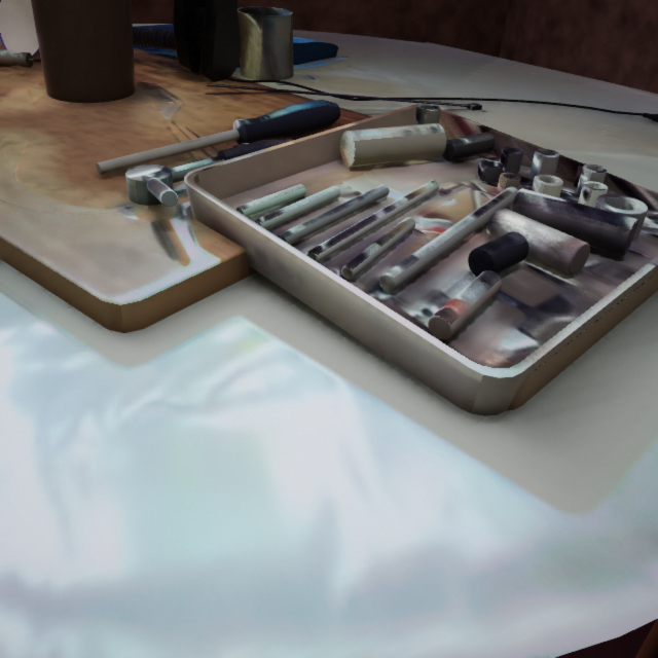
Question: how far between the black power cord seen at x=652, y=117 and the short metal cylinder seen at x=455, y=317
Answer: Approximately 66.7 centimetres.

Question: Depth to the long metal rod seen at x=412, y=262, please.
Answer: Approximately 43.2 centimetres.

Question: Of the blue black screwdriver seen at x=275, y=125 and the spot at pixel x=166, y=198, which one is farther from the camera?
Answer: The blue black screwdriver seen at x=275, y=125.

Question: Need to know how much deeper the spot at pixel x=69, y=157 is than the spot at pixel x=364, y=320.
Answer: Approximately 19.9 centimetres.

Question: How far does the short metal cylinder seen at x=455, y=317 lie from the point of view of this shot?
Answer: Approximately 37.7 centimetres.

